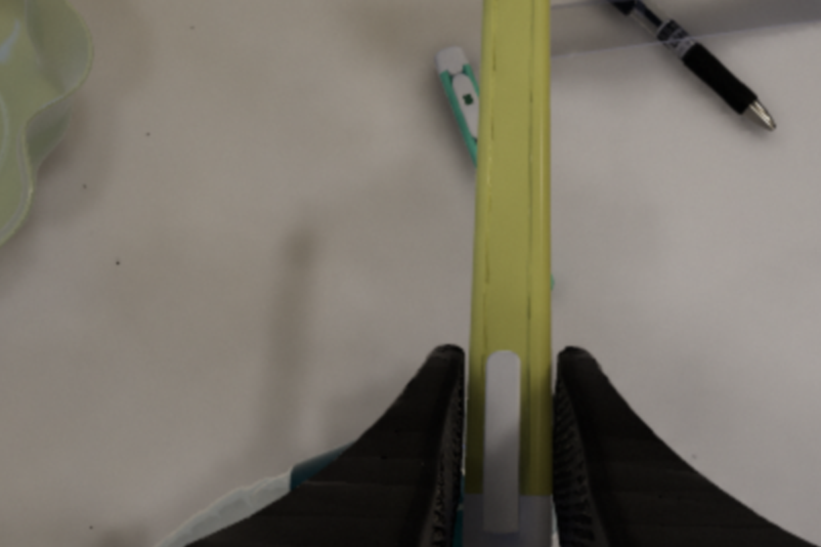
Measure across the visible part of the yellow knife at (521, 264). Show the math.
Physical span ≈ 1.4 cm
Edge pixels: (473, 264), (550, 264)
Span in the image = 550 - 473 = 77 px
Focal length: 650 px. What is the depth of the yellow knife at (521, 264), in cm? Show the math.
Depth = focal length × physical span / span in the image = 650 × 1.4 / 77 = 11.8 cm
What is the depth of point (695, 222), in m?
0.296
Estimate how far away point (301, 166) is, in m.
0.300
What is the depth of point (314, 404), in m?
0.272
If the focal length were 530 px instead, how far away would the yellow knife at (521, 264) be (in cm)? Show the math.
Depth = focal length × physical span / span in the image = 530 × 1.4 / 77 = 9.6 cm
